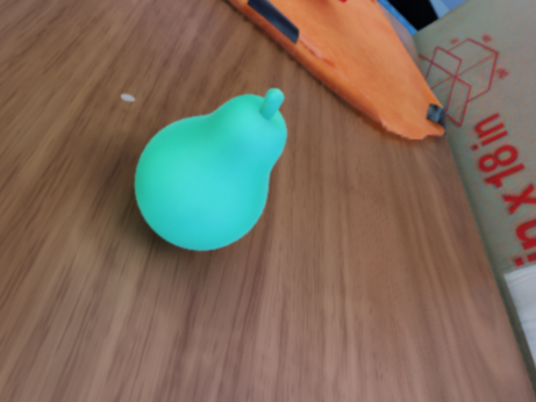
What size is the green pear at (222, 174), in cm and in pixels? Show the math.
Physical span ≈ 4.4 cm
Endpoints: (139, 208), (282, 150)
Span in the image = √((282 - 139)² + (208 - 150)²) = 154 px
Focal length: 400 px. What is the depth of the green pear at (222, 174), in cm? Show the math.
Distance from the camera = focal length · physical span / span in the image = 400 · 4.4 / 154 = 11.4 cm
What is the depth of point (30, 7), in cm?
14.3
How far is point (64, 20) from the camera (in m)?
0.150
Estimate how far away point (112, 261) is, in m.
0.113
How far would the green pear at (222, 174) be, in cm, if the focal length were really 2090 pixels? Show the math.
Distance from the camera = focal length · physical span / span in the image = 2090 · 4.4 / 154 = 59.7 cm
